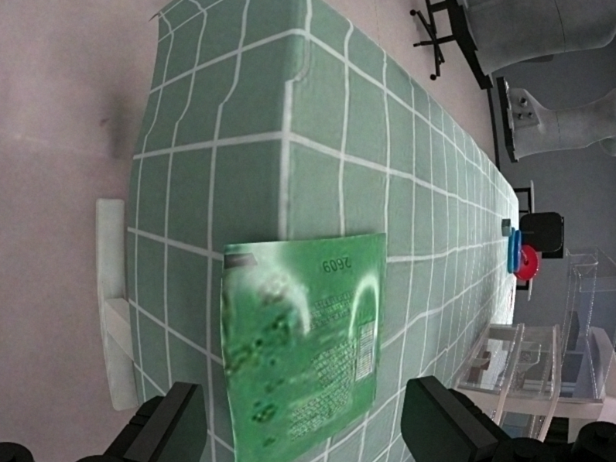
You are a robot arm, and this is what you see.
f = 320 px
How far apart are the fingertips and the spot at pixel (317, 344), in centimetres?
roughly 3.7 centimetres
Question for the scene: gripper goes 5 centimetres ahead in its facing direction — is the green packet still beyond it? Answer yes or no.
no
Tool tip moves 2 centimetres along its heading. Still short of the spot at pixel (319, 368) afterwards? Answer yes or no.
yes
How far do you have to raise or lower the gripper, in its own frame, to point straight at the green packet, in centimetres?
You need 2.2 centimetres up.
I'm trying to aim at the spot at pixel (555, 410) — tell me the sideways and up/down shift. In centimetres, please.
27.9 centimetres to the right and 16.0 centimetres down.
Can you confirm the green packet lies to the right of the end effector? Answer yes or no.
no
